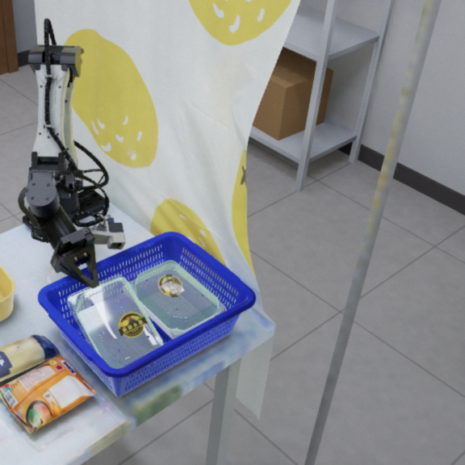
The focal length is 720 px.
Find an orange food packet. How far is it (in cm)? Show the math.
Location: (49, 399)
Edge pixels: (11, 412), (78, 372)
Span in the image = sqrt((78 - 11)^2 + (412 - 372)^2) = 78 px
Actual span ≈ 13.7 cm
Depth = focal length * actual span / span in the image = 720 * 13.7 / 78 = 126.5 cm
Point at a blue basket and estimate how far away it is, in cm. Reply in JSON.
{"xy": [178, 242], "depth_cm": 149.2}
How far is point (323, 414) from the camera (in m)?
1.583
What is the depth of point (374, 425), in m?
2.166
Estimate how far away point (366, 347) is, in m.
2.421
